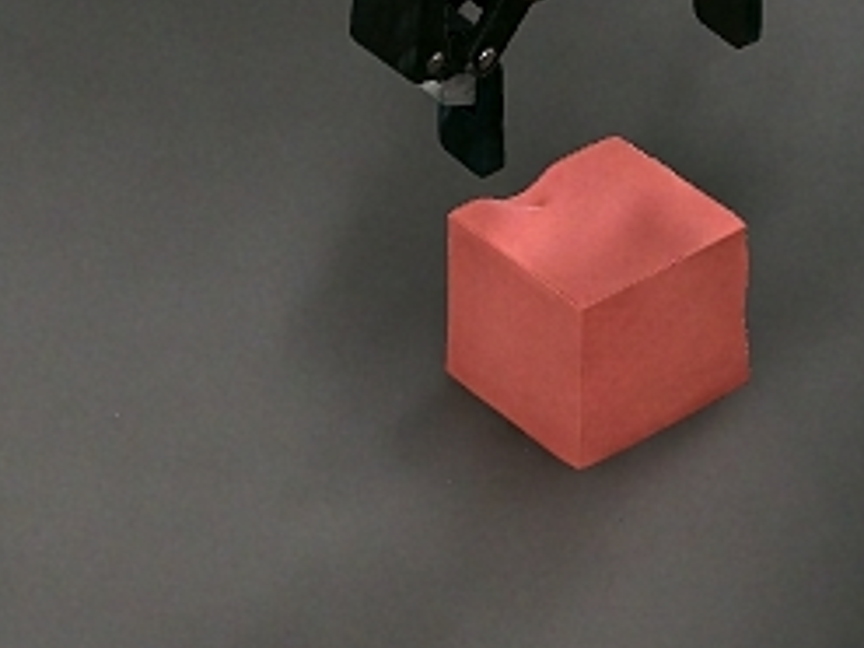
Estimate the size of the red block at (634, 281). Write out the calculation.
Actual span ≈ 9.9 cm
Endpoints: (449, 374), (744, 227)
Apparent span = sqrt((744 - 449)^2 + (374 - 227)^2) = 330 px
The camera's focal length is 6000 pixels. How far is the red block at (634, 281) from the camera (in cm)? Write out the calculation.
Distance = focal length * actual span / apparent span = 6000 * 9.9 / 330 = 180.0 cm
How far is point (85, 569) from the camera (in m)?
1.676
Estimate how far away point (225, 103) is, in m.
1.840
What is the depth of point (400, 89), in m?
1.840
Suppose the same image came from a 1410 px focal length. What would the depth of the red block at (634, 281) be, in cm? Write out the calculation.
Distance = focal length * actual span / apparent span = 1410 * 9.9 / 330 = 42.3 cm
